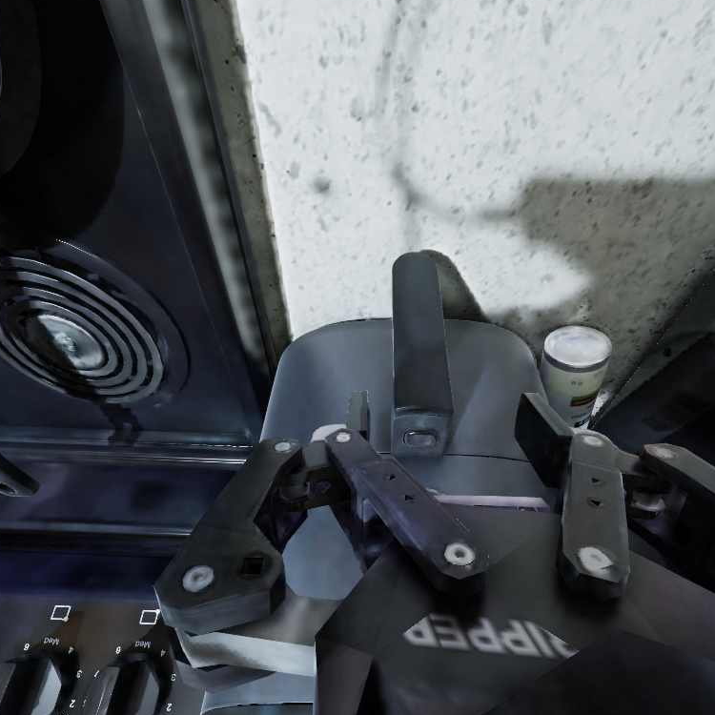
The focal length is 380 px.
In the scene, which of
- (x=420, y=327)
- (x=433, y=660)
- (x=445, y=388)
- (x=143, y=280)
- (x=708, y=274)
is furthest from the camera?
(x=708, y=274)

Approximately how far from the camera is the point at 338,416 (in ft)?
0.872

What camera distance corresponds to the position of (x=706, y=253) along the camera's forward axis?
302 mm

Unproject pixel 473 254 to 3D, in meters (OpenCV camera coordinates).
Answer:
(0.094, -0.079, 0.314)

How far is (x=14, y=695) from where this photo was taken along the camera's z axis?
0.243 m

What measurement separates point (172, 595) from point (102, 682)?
285 millimetres

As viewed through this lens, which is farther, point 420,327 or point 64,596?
point 64,596

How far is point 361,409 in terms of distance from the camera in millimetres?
142

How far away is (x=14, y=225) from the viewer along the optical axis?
0.264 meters

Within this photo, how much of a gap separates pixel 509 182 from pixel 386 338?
5.59 inches

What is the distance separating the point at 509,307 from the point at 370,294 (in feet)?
0.411

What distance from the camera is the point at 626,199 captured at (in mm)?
281

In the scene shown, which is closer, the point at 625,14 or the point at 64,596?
the point at 625,14

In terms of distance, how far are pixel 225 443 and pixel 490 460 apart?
278 mm

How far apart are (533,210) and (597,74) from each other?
0.077m

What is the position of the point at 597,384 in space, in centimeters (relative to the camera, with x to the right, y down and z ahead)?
(21.5, 2.8, 33.3)

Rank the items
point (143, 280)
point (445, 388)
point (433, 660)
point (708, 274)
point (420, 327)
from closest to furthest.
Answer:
point (433, 660), point (445, 388), point (420, 327), point (143, 280), point (708, 274)

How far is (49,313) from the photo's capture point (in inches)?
11.74

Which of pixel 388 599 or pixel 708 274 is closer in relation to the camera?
pixel 388 599

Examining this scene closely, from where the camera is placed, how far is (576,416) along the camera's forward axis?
0.357m

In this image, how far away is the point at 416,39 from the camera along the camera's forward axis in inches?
9.19

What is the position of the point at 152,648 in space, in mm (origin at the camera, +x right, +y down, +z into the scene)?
(-159, 230, 276)

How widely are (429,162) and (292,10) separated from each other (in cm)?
11.0
